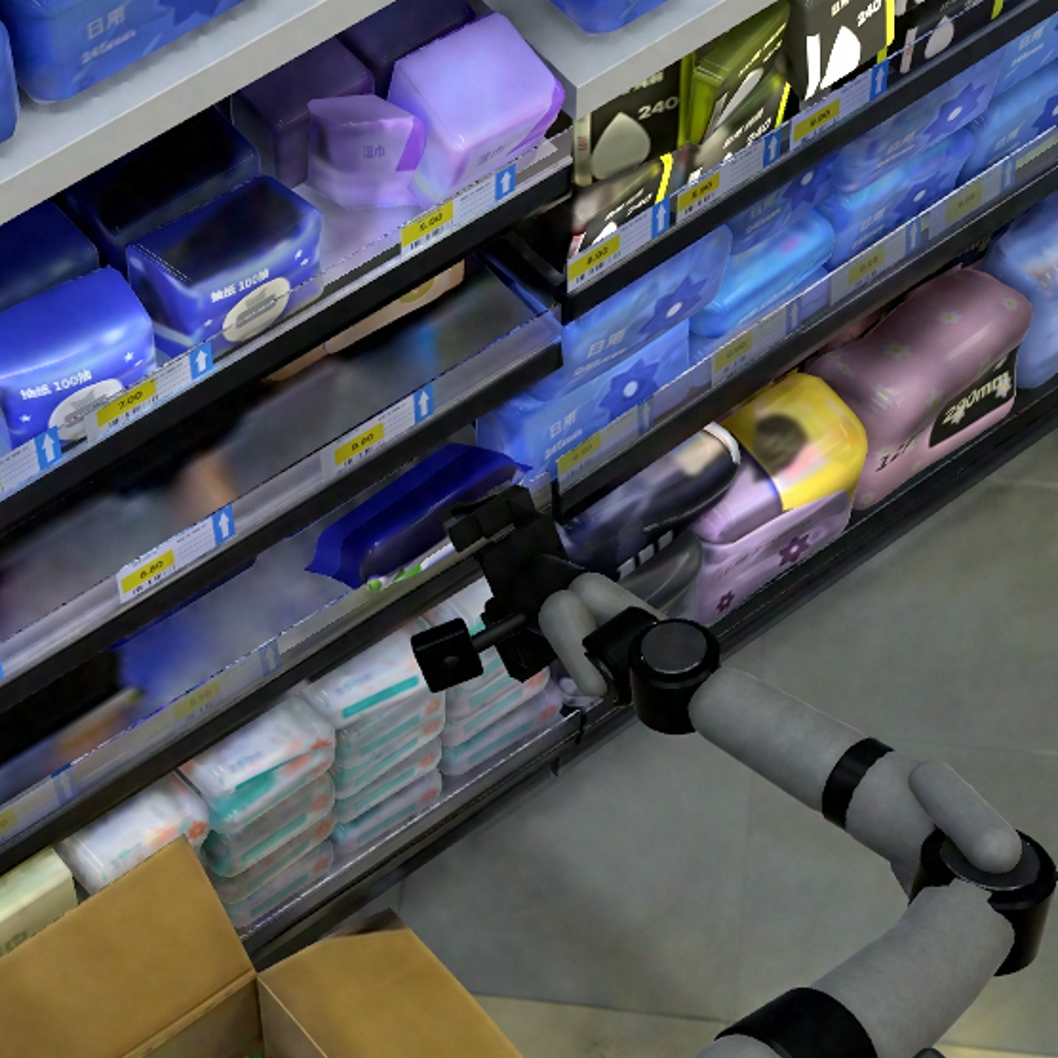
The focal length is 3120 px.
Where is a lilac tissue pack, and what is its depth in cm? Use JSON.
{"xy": [358, 137], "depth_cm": 207.4}
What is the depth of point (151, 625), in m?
2.381
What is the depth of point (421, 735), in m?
2.545
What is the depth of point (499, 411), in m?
2.411
